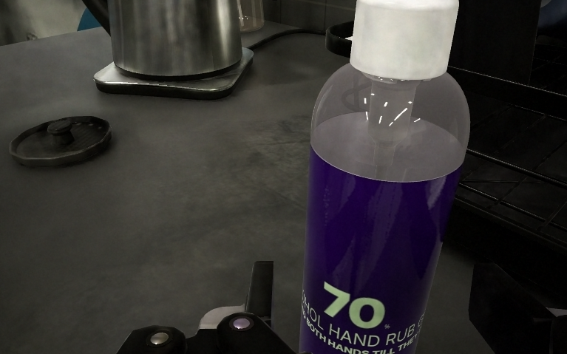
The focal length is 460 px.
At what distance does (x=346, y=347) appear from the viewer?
0.164m

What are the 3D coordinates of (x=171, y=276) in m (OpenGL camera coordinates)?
(-0.068, -0.060, -0.280)

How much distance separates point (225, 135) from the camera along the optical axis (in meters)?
0.441

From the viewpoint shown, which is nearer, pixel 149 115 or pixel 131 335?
pixel 131 335

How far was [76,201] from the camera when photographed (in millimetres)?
345

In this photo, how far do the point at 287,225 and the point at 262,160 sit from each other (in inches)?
3.70

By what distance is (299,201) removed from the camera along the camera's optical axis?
0.349 meters

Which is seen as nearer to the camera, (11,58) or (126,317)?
(126,317)

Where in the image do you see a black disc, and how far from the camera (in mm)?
(72, 143), 413 mm

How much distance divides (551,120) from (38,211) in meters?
0.456

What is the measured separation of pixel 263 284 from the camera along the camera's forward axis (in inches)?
5.36

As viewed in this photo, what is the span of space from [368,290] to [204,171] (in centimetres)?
25.7

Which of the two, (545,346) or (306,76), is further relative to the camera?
(306,76)

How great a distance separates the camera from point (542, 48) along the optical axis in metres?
0.542

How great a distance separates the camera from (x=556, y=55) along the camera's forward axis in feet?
1.763

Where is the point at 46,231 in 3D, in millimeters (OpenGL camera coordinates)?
(-161, -37, -314)

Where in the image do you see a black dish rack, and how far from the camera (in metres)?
(557, 103), 0.201 metres

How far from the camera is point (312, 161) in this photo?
0.143 metres

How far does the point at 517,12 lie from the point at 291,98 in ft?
0.797
